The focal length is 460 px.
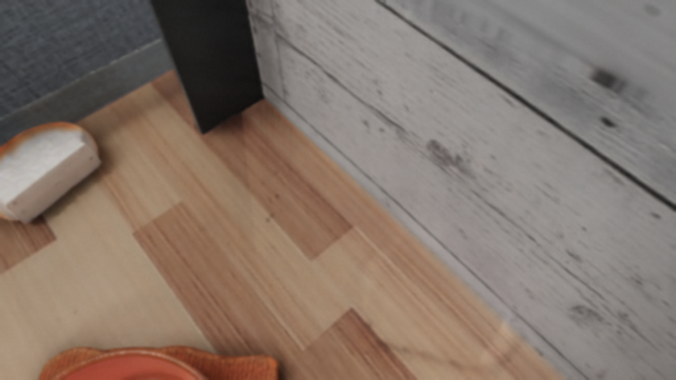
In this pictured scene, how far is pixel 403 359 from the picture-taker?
0.208 meters

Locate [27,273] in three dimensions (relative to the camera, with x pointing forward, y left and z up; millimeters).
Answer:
(228, 156, -42)

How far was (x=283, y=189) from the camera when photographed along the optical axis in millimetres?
254

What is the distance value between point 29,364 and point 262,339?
10.5 cm

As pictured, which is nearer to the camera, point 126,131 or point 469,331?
point 469,331

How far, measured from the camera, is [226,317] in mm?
217

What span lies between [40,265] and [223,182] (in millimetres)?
100

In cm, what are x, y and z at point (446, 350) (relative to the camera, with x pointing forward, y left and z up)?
(21.0, -5.0, -7.4)

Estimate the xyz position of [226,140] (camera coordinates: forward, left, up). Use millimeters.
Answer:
(271, 66, 29)

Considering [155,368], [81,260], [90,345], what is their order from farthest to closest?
[81,260] > [90,345] > [155,368]

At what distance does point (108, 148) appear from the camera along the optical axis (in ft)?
0.878

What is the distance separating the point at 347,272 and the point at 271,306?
0.041 meters

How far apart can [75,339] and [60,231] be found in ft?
0.199

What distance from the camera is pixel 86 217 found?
244mm

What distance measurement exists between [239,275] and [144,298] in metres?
0.047

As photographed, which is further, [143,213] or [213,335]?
[143,213]

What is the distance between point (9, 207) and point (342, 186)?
0.169 m

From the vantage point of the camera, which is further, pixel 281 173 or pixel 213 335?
pixel 281 173

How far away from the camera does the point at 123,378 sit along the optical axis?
192mm

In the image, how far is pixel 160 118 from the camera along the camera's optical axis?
27.9 centimetres

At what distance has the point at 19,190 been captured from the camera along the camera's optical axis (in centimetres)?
22.9

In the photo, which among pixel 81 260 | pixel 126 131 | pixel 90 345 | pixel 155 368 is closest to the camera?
pixel 155 368

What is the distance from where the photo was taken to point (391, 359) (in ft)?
0.682
